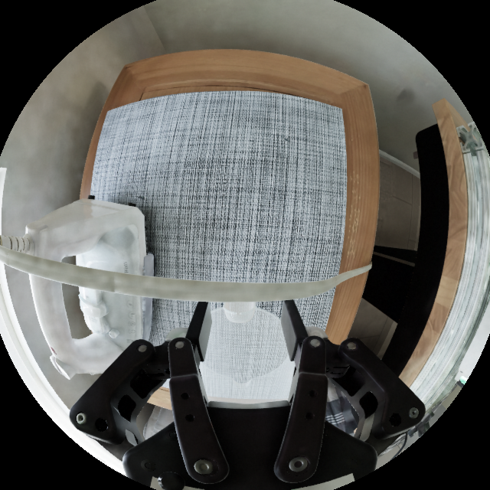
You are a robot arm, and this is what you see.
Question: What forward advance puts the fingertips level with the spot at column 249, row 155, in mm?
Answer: Close to 94 mm.

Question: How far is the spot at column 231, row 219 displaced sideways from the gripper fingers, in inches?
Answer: My estimate is 0.6 in to the left.

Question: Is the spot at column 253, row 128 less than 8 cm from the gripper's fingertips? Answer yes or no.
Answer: no

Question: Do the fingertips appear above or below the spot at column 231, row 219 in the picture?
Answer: The fingertips appear below the spot at column 231, row 219 in the picture.

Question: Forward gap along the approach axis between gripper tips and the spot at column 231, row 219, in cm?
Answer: 8.2 cm.

